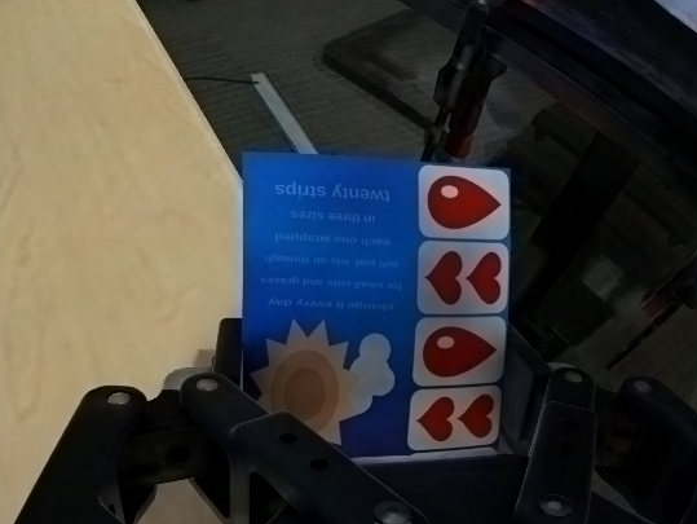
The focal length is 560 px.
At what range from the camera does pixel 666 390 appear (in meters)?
0.12

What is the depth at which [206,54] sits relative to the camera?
5.091 ft

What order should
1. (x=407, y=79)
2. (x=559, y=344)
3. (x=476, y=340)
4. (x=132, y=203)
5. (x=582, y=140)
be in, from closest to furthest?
1. (x=476, y=340)
2. (x=132, y=203)
3. (x=559, y=344)
4. (x=582, y=140)
5. (x=407, y=79)

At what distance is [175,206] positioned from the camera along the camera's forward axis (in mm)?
255

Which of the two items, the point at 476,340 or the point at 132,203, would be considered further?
the point at 132,203

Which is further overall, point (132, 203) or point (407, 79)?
point (407, 79)

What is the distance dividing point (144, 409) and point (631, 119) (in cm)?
32.0

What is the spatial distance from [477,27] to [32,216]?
280 mm

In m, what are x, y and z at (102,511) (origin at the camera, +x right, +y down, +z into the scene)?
(-0.037, 0.039, 0.074)

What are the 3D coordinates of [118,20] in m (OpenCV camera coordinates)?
(-0.157, -0.175, 0.348)

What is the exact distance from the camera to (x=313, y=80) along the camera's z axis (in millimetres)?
1532

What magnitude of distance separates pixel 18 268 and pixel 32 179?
5.7cm

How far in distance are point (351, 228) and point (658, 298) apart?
0.36 meters

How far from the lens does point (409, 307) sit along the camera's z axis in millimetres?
147

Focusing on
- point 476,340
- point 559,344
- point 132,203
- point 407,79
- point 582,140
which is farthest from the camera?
point 407,79

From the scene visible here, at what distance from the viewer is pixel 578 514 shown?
2.98 inches

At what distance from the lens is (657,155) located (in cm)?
30.6

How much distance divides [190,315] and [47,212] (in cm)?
9.5

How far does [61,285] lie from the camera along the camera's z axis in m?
0.22

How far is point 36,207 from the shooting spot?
0.24 metres

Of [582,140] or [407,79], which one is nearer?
[582,140]

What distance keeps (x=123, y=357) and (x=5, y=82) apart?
0.725ft

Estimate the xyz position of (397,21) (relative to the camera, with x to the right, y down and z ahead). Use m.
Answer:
(0.188, -0.822, 1.804)
